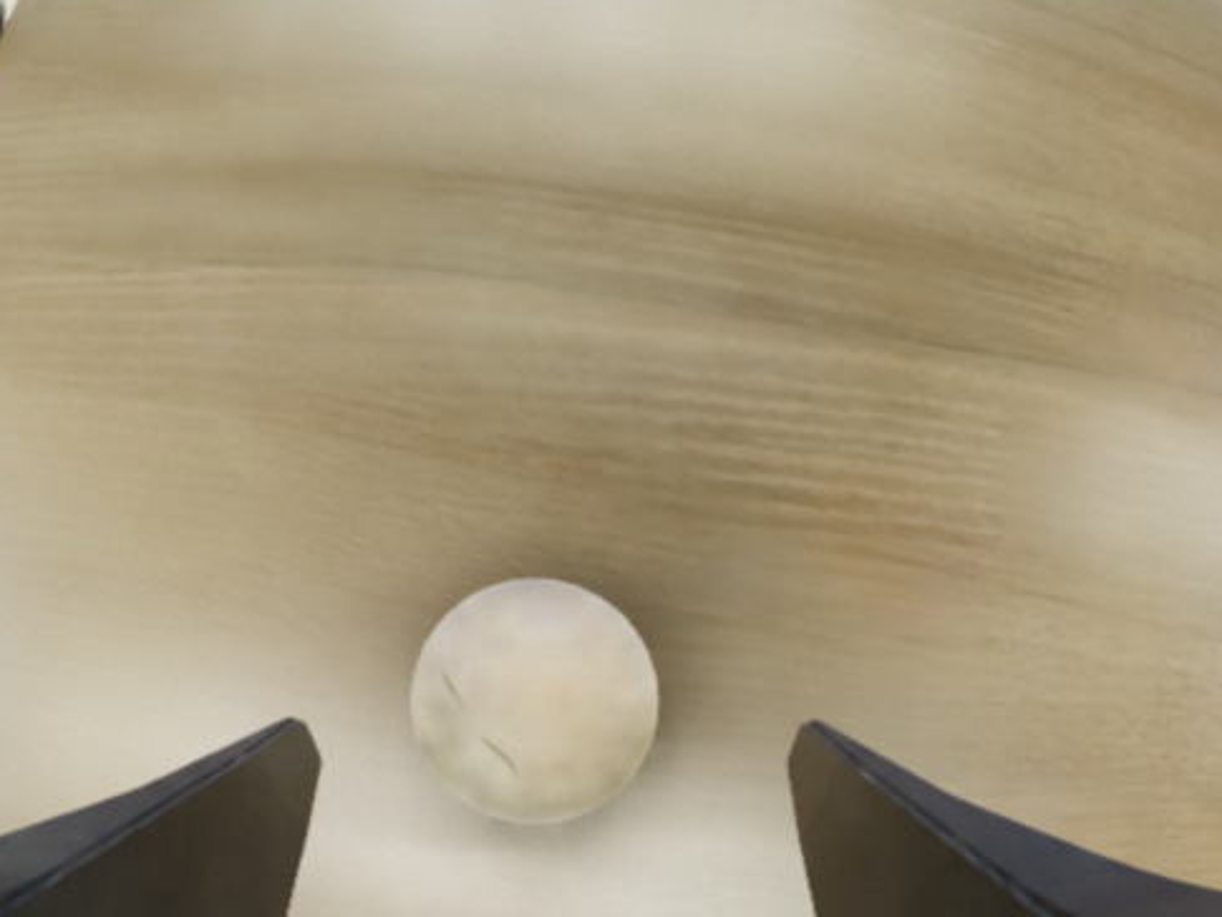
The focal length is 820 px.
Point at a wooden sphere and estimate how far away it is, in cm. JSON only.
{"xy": [505, 678], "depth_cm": 11.7}
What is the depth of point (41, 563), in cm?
15.8
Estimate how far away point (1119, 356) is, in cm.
15.9
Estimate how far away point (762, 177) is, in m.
0.16
